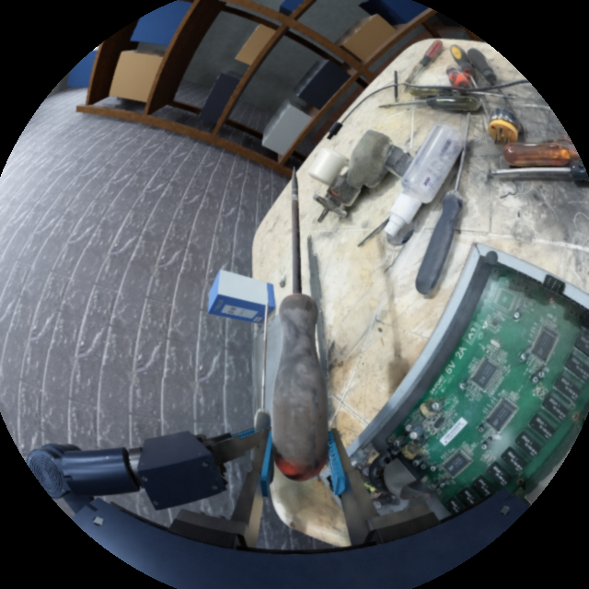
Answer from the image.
far object the dark grey cord @ (x=334, y=131) vs the clear spray bottle @ (x=433, y=168): dark grey cord
measured distance the blue white bulb carton @ (x=247, y=293) to the grey handled screwdriver @ (x=434, y=259) (centimetres): 34
straight-line distance the clear spray bottle @ (x=433, y=168) to the spot at pixel (x=405, y=87) (centimetres): 26
distance from the grey mechanical component @ (x=354, y=171) to the dark grey cord @ (x=334, y=131) (centimetres): 25
